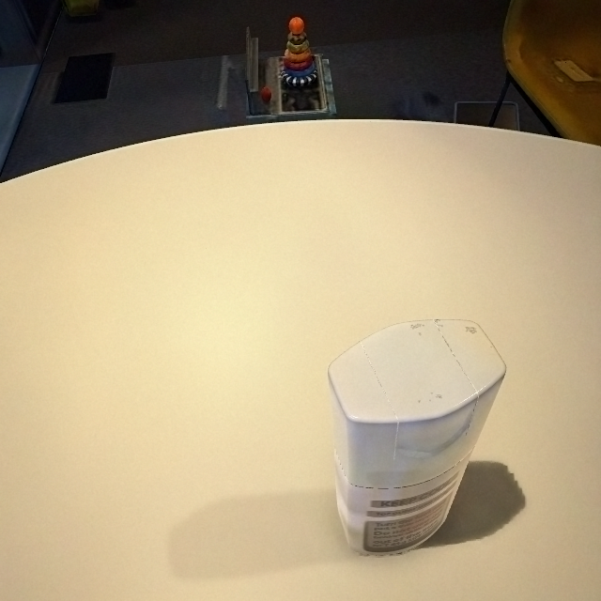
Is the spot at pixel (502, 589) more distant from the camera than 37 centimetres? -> no
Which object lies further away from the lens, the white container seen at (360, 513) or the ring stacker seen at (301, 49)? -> the ring stacker
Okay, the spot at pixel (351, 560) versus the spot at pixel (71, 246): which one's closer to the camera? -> the spot at pixel (351, 560)
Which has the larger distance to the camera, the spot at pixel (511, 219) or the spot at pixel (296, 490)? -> the spot at pixel (511, 219)
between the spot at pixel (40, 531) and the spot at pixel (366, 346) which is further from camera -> the spot at pixel (40, 531)
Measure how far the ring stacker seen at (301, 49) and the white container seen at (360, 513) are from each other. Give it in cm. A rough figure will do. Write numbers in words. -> one hundred seventy-five centimetres
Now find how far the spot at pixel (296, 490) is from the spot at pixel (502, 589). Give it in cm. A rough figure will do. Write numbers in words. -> nine centimetres
